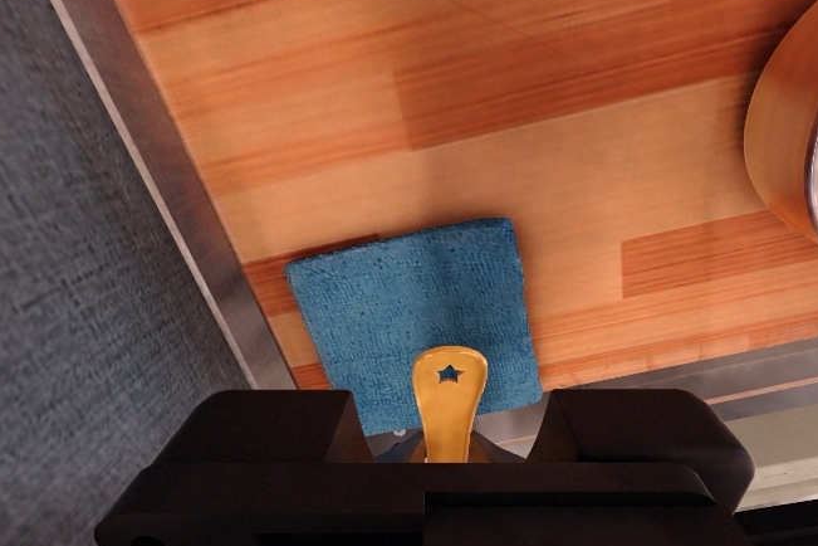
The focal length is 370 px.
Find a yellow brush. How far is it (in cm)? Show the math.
Location: (435, 406)
Edges: (417, 404), (477, 404)
Apparent span = 477 - 417 = 60 px
Physical span ≈ 2.3 cm
Depth = focal length · physical span / apparent span = 370 · 2.3 / 60 = 14.2 cm
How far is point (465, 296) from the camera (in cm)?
16.7
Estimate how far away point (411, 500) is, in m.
0.034
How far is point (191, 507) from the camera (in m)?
0.034
